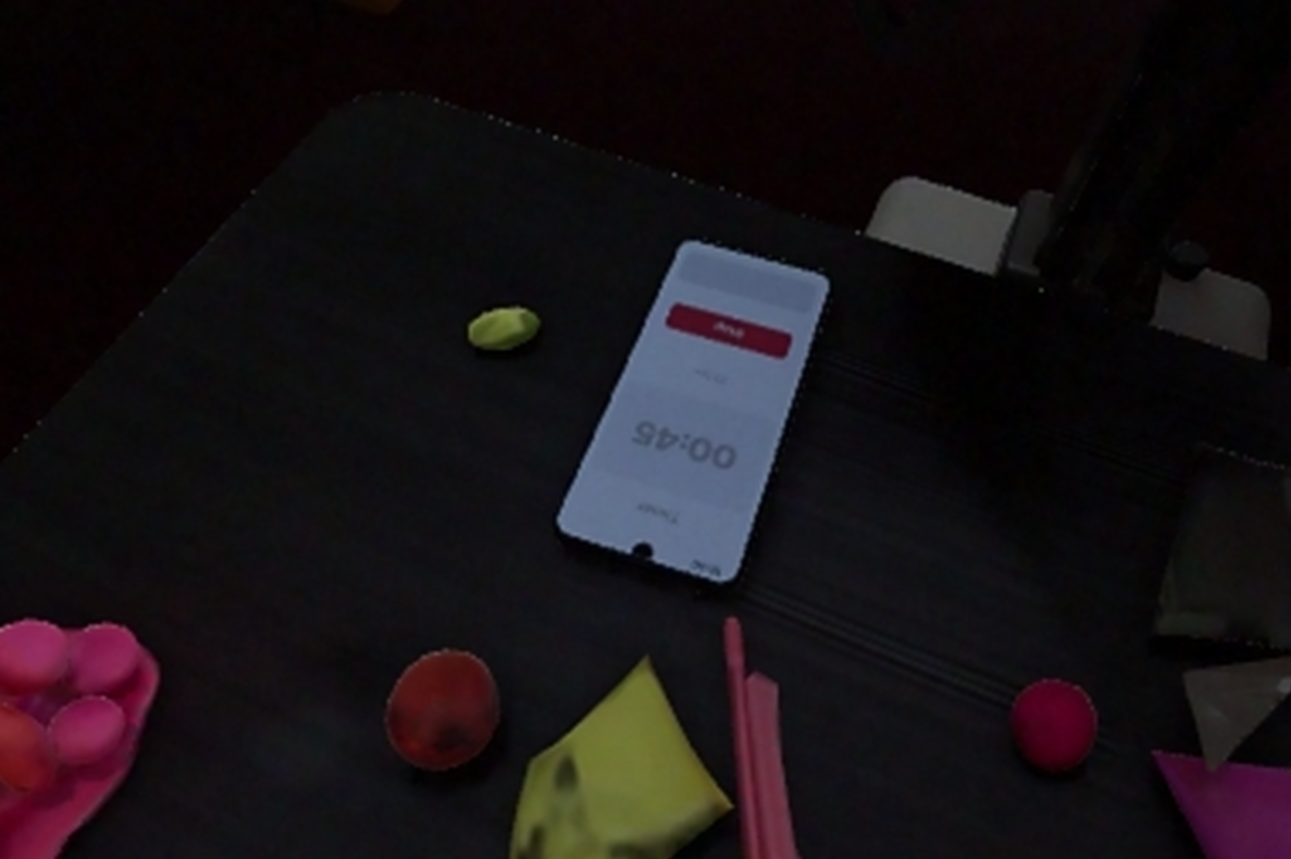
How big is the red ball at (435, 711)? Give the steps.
Actual size ≈ 3.1 cm
Opposite edges: (388, 711), (498, 711)
Size in the image = 498 - 388 = 110 px
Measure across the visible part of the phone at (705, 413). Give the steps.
Actual size ≈ 7.0 cm
Opposite edges: (612, 383), (787, 440)
Size in the image = sqrt((787 - 612)^2 + (440 - 383)^2) = 184 px
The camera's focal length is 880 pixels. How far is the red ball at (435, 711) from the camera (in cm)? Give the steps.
Distance from the camera = focal length * actual size / size in the image = 880 * 3.1 / 110 = 24.8 cm
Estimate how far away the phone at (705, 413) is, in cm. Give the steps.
Distance from the camera = focal length * actual size / size in the image = 880 * 7.0 / 184 = 33.5 cm
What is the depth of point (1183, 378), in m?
0.36
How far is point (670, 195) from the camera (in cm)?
40.4
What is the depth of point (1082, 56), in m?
1.54
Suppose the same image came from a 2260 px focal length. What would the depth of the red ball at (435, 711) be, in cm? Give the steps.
Distance from the camera = focal length * actual size / size in the image = 2260 * 3.1 / 110 = 63.7 cm
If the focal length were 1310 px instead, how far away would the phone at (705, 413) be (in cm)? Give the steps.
Distance from the camera = focal length * actual size / size in the image = 1310 * 7.0 / 184 = 49.8 cm
